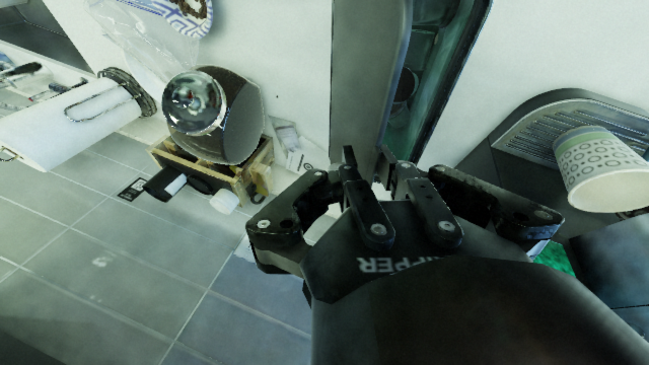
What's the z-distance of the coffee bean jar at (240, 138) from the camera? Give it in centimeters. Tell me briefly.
Looks like 49.3 centimetres.
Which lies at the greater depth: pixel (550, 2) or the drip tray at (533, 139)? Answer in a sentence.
That would be the drip tray at (533, 139).
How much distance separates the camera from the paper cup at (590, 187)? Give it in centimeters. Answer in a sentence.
The paper cup at (590, 187) sits about 31.9 centimetres away.
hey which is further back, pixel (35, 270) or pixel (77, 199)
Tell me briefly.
Pixel (77, 199).
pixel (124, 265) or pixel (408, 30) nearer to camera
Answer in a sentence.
That's pixel (408, 30).
